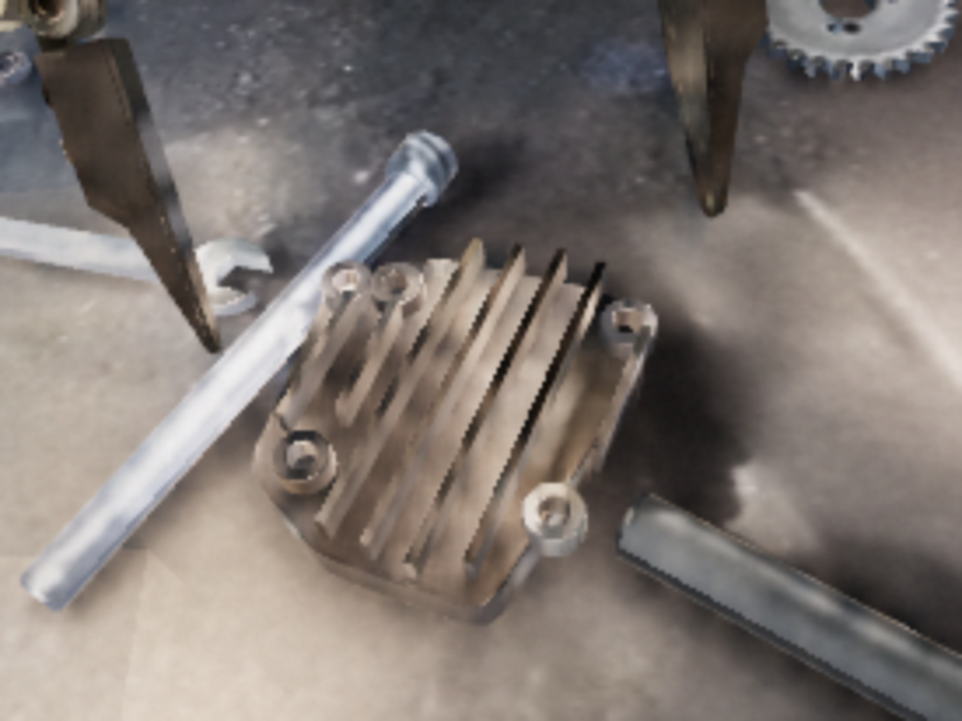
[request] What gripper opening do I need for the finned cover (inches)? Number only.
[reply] 3.0
